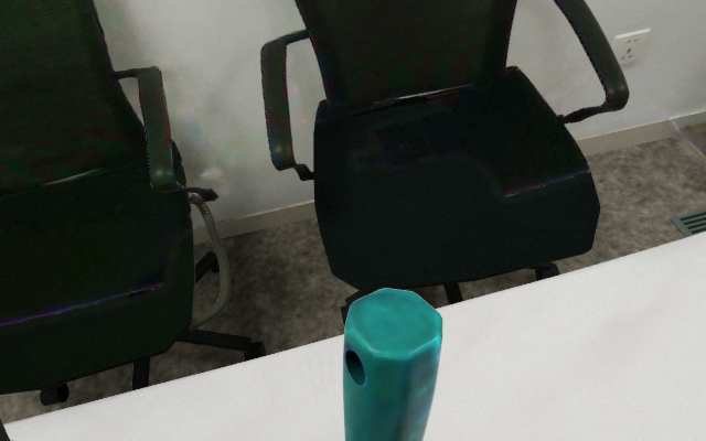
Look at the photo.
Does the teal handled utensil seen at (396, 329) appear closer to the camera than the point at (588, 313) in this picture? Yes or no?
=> yes
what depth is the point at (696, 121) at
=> 155.4cm
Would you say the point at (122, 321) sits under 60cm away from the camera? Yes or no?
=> no
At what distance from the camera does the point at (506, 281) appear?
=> 133.7cm
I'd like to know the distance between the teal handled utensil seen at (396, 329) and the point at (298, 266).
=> 136.8cm
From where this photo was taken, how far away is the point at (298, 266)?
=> 146.6cm
